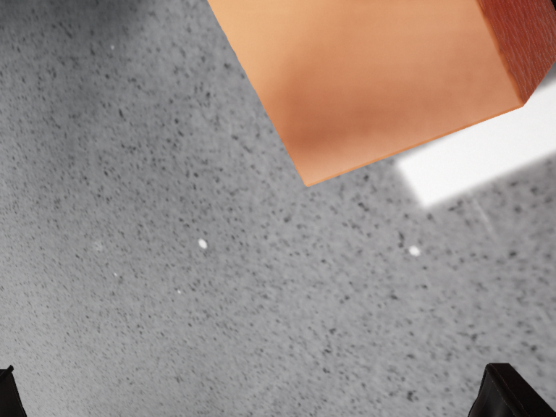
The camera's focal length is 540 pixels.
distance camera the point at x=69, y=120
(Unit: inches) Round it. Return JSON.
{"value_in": 12}
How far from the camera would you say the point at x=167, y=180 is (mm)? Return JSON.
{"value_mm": 280}
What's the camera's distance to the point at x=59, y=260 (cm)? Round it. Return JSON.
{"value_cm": 38}
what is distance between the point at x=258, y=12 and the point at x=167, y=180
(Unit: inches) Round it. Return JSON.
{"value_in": 6}
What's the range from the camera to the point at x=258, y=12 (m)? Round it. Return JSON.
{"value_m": 0.14}
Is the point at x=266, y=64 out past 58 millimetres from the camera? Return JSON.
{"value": true}
